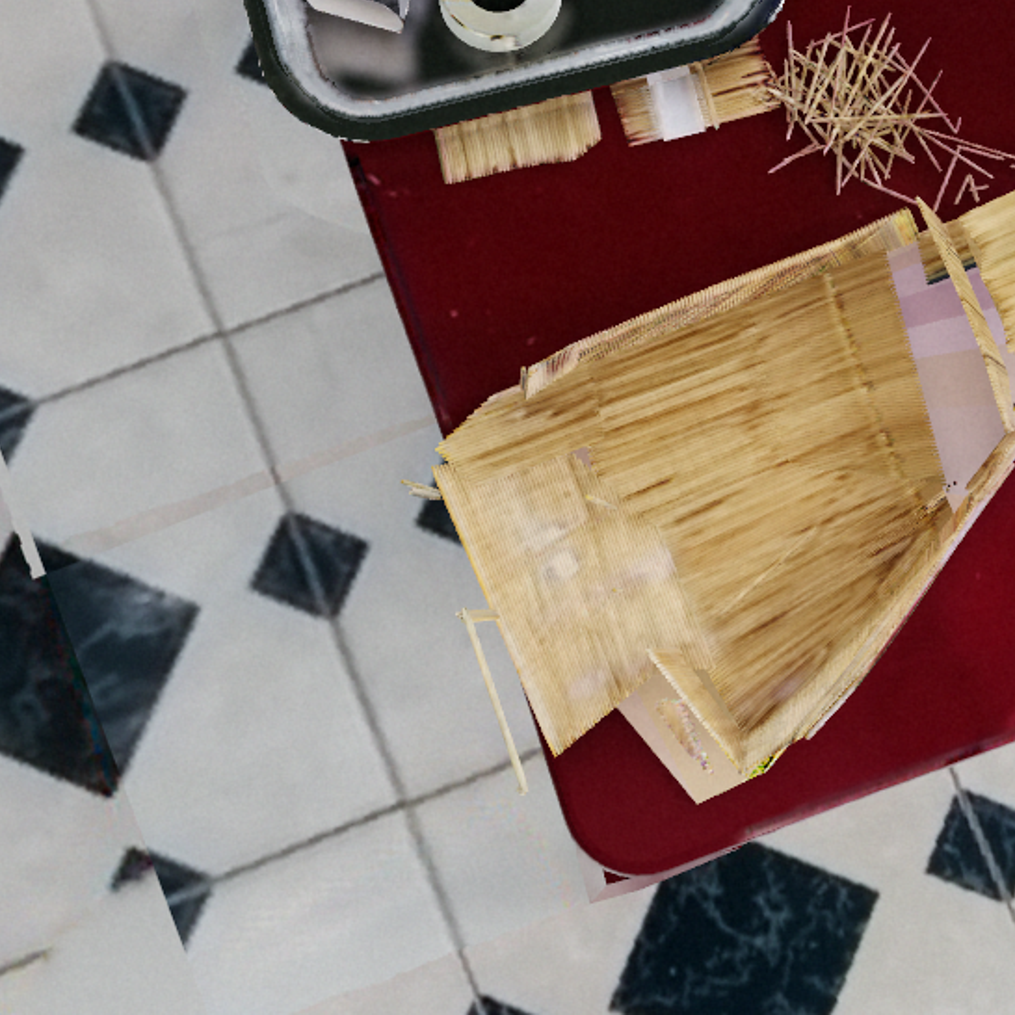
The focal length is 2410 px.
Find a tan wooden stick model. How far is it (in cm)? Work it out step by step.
Location: (605, 504)
Edge pixels: (736, 277), (890, 643)
Size in pixels = √((890 − 736)² + (643 − 277)²) = 397 px
Actual size ≈ 15.3 cm
Distance = focal length × actual size / size in pixels = 2410 × 15.3 / 397 = 92.9 cm
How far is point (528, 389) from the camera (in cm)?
90.3
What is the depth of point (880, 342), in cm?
93.4
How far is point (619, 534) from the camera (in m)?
0.912
